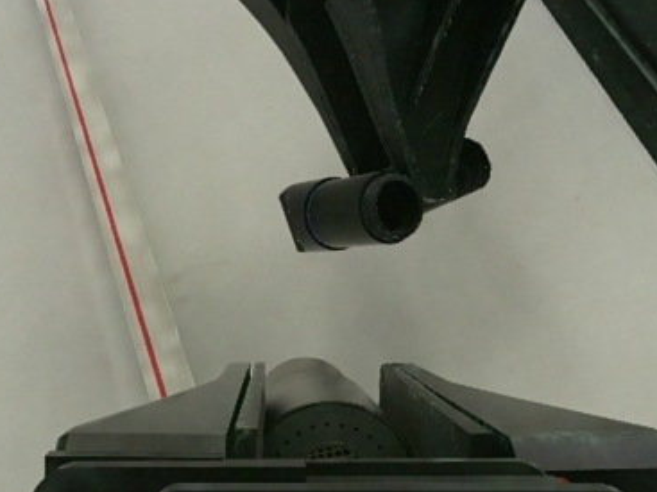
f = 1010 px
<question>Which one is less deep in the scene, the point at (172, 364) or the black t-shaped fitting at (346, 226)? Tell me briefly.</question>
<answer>the black t-shaped fitting at (346, 226)</answer>
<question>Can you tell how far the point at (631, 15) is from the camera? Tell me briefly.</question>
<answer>Estimated at 576 mm.</answer>
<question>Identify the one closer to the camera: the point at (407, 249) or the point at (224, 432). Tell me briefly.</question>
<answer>The point at (224, 432), I think.</answer>
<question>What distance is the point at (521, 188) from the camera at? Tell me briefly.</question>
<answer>Roughly 501 mm.</answer>
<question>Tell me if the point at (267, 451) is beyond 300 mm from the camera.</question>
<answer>No</answer>
